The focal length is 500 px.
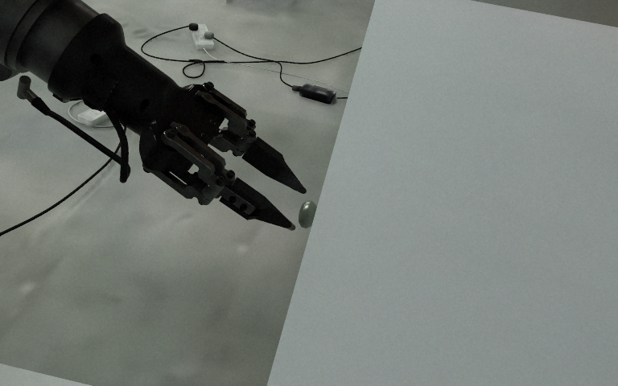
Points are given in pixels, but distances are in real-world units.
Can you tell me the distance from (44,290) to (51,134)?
63.3 cm

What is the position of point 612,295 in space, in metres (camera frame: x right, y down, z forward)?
(0.112, 0.038, 0.184)

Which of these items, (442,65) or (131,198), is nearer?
(442,65)

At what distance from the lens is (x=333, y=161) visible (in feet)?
0.754

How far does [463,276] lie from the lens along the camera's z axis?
18.2 centimetres

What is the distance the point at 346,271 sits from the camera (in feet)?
0.579

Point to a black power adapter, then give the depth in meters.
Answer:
(306, 91), 1.886 meters

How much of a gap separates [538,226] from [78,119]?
5.311 ft

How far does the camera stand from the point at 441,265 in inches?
7.27

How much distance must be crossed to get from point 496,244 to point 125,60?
0.275m

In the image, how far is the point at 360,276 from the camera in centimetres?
17.5

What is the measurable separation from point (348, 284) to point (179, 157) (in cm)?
21.4

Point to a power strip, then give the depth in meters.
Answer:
(202,35), 2.187 meters

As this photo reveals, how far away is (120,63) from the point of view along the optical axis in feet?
1.126

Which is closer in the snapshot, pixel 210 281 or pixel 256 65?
pixel 210 281

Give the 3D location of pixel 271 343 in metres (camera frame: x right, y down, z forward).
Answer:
(-0.078, 0.314, 1.034)

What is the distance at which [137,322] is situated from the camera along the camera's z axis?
103.6 centimetres

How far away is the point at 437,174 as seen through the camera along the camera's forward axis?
0.232 m

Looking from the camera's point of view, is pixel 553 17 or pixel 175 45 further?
pixel 175 45
